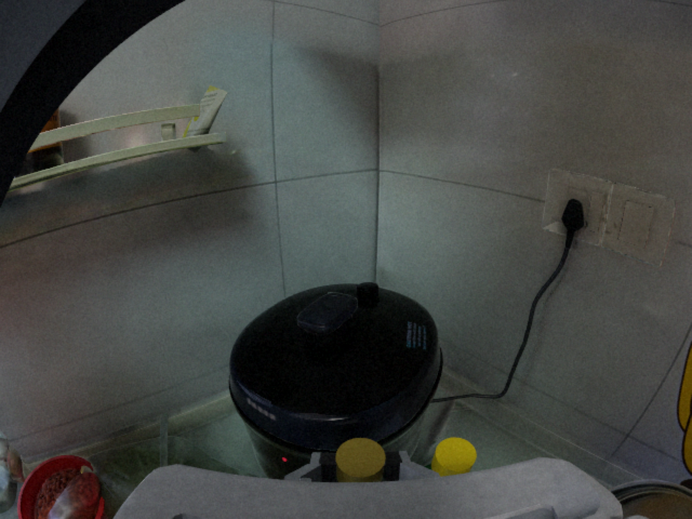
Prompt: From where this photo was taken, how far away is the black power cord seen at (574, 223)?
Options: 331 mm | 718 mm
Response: 331 mm

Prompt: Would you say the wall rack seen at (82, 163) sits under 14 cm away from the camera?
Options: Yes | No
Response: No

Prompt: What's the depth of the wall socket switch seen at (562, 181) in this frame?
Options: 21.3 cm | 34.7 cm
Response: 34.7 cm

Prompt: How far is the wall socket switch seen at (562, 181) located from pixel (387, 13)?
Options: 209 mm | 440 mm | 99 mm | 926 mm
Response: 440 mm

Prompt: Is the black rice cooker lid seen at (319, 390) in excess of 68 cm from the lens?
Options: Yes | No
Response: No

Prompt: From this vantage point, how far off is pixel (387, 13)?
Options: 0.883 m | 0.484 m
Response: 0.484 m

